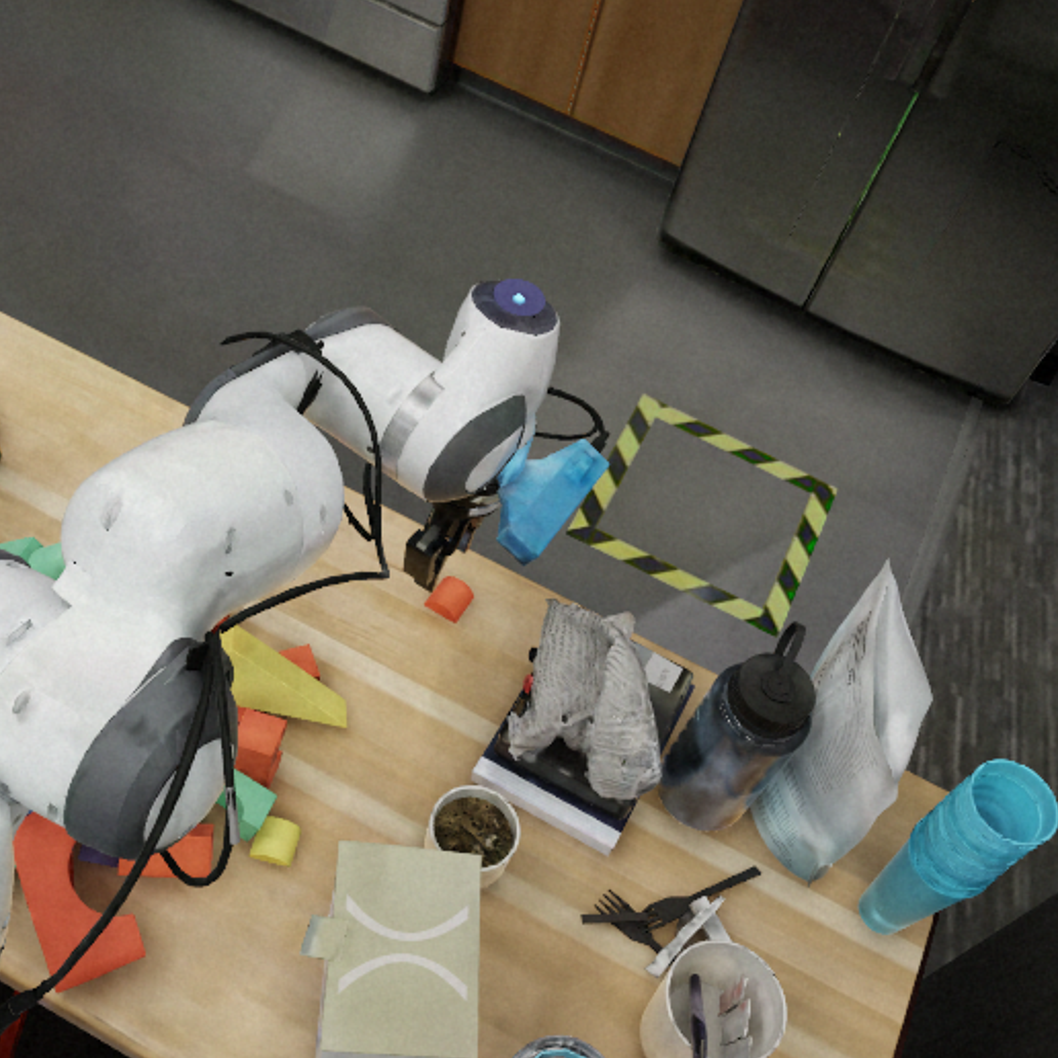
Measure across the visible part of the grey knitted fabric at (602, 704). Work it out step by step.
Actual size ≈ 12.4 cm
Opposite edges: (525, 679), (656, 722)
Apparent size = √((656 - 525)² + (722 - 679)²) = 138 px
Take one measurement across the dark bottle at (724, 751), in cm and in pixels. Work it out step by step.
Actual size ≈ 9.0 cm
Opposite edges: (685, 723), (768, 784)
Apparent size = √((768 - 685)² + (784 - 723)²) = 103 px
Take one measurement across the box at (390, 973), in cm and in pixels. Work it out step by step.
Actual size ≈ 11.6 cm
Opposite edges: (323, 972), (479, 976)
Apparent size = √((479 - 323)² + (976 - 972)²) = 156 px
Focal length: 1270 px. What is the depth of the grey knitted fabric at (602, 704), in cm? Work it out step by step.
Distance = focal length × actual size / apparent size = 1270 × 12.4 / 138 = 114.1 cm
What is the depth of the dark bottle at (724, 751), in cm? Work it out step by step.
Distance = focal length × actual size / apparent size = 1270 × 9.0 / 103 = 111.0 cm
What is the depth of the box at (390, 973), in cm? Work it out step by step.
Distance = focal length × actual size / apparent size = 1270 × 11.6 / 156 = 94.4 cm
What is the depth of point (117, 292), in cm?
277.0
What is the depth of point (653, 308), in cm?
304.2
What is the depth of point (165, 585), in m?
0.664
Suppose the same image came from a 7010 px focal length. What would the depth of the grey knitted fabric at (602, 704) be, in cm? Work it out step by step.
Distance = focal length × actual size / apparent size = 7010 × 12.4 / 138 = 629.9 cm
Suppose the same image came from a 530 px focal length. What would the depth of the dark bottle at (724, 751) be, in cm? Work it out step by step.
Distance = focal length × actual size / apparent size = 530 × 9.0 / 103 = 46.3 cm
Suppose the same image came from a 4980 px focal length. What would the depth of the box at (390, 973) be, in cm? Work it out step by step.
Distance = focal length × actual size / apparent size = 4980 × 11.6 / 156 = 370.3 cm
